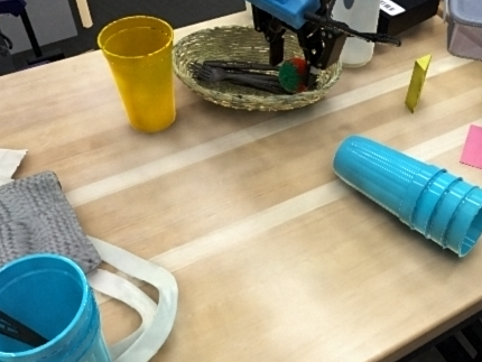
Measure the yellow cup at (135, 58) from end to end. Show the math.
Actual size ≈ 14.0 cm
Endpoints: (135, 16), (137, 129)
Apparent size = √((137 − 135)² + (129 − 16)²) = 113 px
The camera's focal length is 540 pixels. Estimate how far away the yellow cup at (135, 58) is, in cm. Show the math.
Depth = focal length × actual size / apparent size = 540 × 14.0 / 113 = 66.9 cm
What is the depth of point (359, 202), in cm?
62.7
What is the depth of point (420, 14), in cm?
84.6
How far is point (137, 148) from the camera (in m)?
0.674
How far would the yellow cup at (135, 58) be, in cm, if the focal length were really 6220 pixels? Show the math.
Depth = focal length × actual size / apparent size = 6220 × 14.0 / 113 = 770.6 cm
